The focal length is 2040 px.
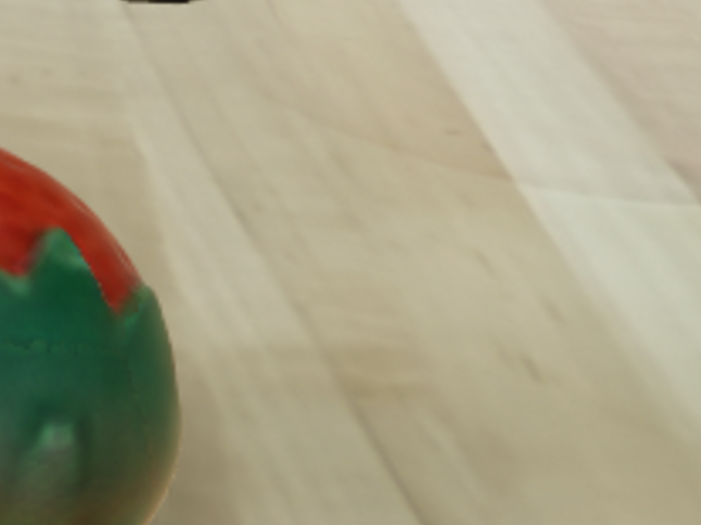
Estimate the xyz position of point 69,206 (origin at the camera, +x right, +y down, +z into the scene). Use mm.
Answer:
(-23, -4, 165)

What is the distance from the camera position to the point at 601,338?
247 mm

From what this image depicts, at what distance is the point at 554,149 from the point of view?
29.7cm

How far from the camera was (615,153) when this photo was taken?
0.985 ft

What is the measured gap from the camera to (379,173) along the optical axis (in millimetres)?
277

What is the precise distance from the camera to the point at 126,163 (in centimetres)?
26.4

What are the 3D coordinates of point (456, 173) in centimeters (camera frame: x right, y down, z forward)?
(1.4, -1.2, 28.3)

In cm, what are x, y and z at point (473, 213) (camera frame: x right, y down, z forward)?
(1.6, -0.6, 27.2)

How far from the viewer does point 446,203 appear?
0.273m

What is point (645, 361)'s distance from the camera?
244mm

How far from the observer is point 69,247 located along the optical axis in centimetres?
15.9

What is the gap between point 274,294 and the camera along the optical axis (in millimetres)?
240
